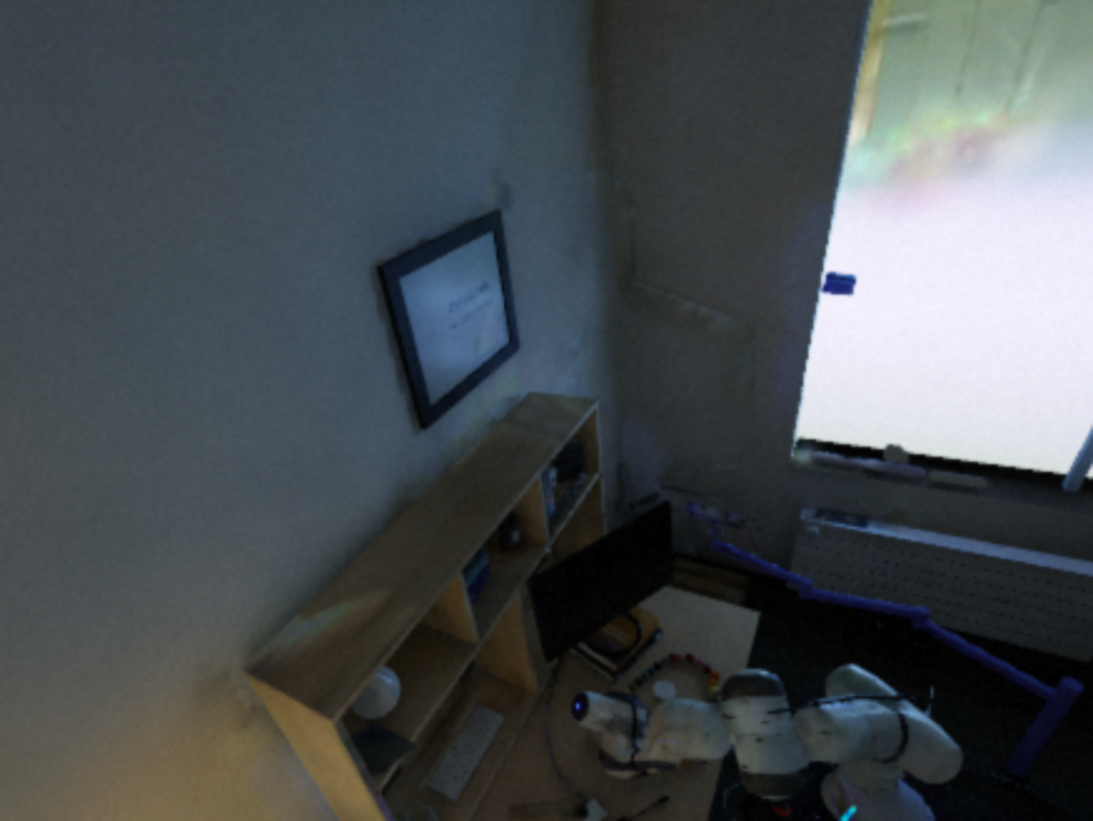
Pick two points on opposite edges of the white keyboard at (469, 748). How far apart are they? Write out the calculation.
Actual size ~ 26.9 cm
Edges: (441, 793), (493, 711)
Size in the image = sqrt((493 - 441)**2 + (793 - 711)**2) = 97 px
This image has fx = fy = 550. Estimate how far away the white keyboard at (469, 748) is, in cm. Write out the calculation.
Distance = focal length * actual size / size in the image = 550 * 26.9 / 97 = 152.5 cm
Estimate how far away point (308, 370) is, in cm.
111.4
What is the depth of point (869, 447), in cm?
256.1
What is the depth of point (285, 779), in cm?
126.3
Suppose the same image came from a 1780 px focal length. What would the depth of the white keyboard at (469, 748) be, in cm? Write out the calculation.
Distance = focal length * actual size / size in the image = 1780 * 26.9 / 97 = 493.6 cm
